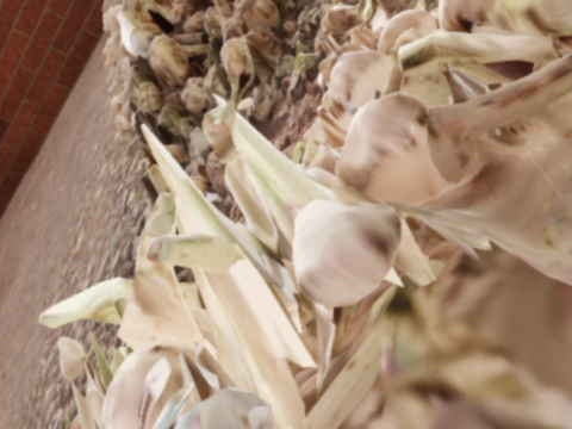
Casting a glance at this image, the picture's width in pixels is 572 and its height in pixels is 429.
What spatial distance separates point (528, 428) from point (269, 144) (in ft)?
0.462

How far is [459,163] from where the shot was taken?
0.731 feet

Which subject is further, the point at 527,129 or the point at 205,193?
the point at 205,193

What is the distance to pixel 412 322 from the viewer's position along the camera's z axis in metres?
0.239

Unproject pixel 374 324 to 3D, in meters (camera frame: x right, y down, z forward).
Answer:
(0.036, 0.044, 0.258)

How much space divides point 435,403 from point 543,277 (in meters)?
0.058

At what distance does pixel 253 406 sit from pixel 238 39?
58.4cm

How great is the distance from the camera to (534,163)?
225 mm

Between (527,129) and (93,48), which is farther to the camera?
(93,48)

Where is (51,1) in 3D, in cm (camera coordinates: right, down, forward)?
(-77.4, -70.3, 206.6)

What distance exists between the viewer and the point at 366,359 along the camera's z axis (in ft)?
0.825

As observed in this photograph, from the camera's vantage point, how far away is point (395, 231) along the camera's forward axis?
0.667 ft

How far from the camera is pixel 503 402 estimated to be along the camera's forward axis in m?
0.221

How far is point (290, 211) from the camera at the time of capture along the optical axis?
0.242 meters

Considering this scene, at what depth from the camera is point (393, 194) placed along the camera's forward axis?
22.2 cm

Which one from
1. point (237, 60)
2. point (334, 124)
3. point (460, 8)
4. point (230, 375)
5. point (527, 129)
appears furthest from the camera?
point (237, 60)

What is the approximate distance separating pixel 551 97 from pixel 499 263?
60 mm

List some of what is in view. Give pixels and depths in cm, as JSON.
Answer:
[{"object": "garlic bulb", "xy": [384, 150], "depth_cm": 21.9}]
